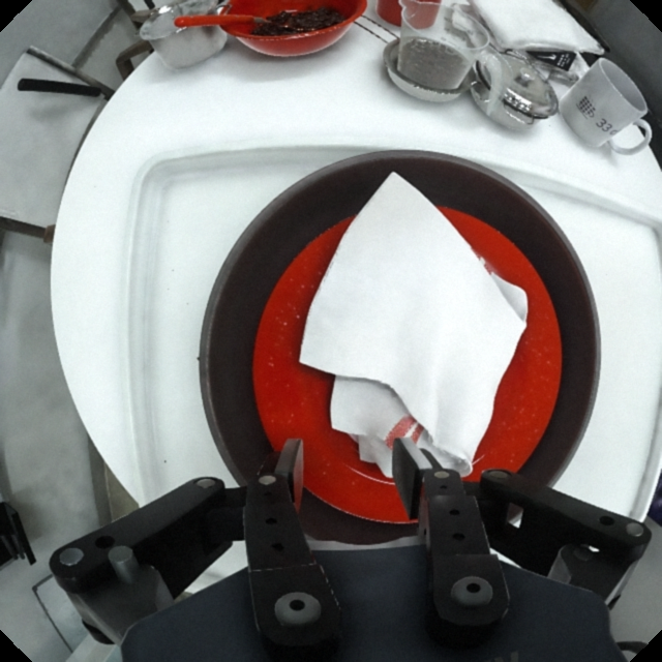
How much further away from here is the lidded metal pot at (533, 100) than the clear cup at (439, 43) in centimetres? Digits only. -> 3.1
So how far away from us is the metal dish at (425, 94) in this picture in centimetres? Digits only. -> 23.5
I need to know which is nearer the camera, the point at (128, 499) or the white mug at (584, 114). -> white mug at (584, 114)
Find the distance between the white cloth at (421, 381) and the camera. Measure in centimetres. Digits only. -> 19.6
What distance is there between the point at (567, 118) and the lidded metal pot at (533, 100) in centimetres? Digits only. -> 11.2
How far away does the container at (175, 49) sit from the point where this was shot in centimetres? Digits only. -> 21.0
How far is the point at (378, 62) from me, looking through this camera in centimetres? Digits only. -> 24.8
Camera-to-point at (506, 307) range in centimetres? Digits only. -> 20.8
